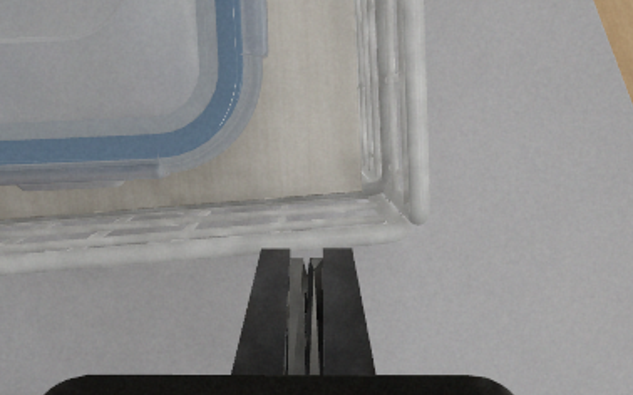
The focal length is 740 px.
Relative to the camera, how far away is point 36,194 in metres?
0.215

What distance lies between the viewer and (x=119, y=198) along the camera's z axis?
0.704 feet

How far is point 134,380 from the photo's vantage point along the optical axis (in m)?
0.034

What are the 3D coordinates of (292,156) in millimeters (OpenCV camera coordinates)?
(-7, -11, 213)

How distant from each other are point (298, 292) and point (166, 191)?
4.72 inches

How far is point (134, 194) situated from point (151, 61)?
0.258 feet

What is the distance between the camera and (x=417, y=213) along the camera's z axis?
16.6 cm

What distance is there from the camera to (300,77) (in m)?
0.211

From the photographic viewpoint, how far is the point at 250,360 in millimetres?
90

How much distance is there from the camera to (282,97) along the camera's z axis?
211mm

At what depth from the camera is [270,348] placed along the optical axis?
0.092m

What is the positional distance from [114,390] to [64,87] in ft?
0.397

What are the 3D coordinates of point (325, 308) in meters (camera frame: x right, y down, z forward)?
(0.001, 0.015, 0.099)

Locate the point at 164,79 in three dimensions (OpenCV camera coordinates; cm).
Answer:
(-2.9, -2.2, 14.4)

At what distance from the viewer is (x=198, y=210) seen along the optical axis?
23.4 cm
